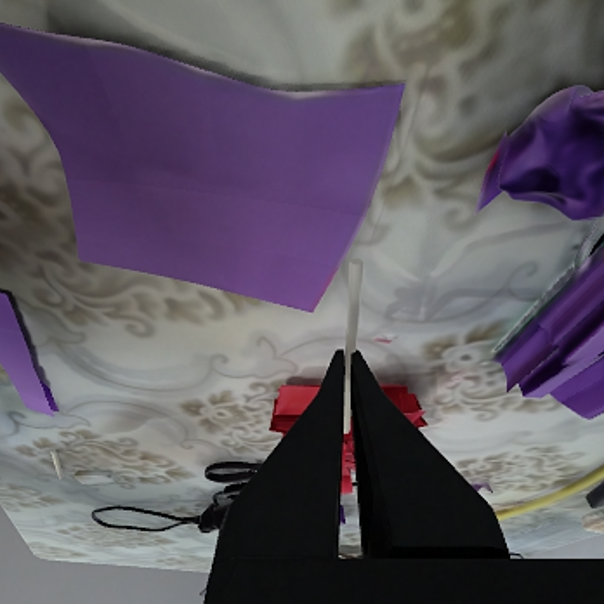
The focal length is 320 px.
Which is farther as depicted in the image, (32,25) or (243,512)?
(32,25)

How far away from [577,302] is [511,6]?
147mm

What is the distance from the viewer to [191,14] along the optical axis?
0.397 feet

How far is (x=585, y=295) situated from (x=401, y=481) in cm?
17.3

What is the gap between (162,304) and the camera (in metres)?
0.225

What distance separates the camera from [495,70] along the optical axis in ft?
0.388

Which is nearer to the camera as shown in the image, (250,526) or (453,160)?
(250,526)

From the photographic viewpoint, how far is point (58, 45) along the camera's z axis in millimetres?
120

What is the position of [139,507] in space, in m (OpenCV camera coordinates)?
(-0.222, 0.291, 0.507)

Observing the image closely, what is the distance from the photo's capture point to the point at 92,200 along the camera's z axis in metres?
0.172

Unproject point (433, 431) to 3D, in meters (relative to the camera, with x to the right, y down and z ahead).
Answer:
(0.135, 0.128, 0.315)

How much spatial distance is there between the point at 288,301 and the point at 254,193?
0.217 ft

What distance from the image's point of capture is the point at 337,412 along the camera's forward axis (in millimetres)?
86

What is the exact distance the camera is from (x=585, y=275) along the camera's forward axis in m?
0.162

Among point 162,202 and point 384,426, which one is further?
point 162,202

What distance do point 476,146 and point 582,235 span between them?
0.086 meters

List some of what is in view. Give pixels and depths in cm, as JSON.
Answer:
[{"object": "large purple paper sheet", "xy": [157, 181], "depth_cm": 16.5}, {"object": "crumpled purple paper", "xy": [592, 157], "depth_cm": 10.6}]

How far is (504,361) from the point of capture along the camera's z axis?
0.224 meters
